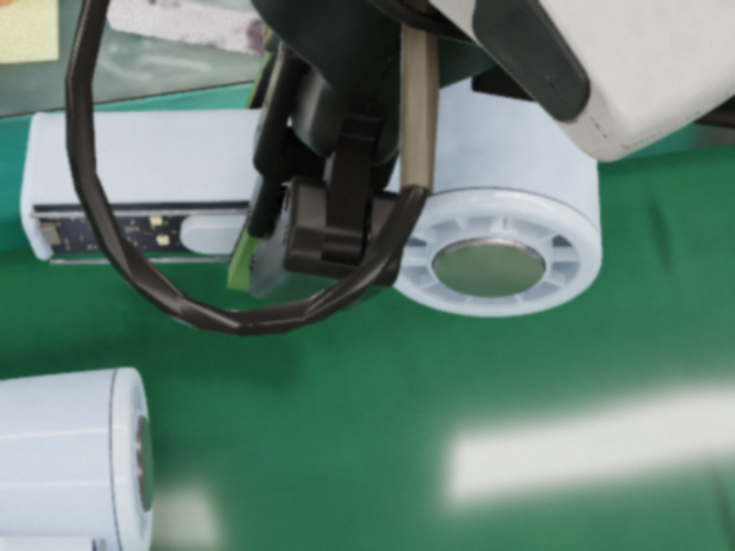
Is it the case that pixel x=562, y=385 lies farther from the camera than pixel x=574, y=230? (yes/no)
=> yes
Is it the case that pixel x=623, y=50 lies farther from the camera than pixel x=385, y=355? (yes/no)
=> no
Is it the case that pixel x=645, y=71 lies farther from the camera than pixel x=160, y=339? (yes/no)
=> no
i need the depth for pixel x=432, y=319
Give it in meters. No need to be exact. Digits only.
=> 0.79
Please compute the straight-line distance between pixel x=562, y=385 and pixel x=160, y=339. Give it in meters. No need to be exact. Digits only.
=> 0.13
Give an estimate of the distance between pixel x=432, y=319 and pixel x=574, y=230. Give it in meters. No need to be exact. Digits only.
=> 0.18
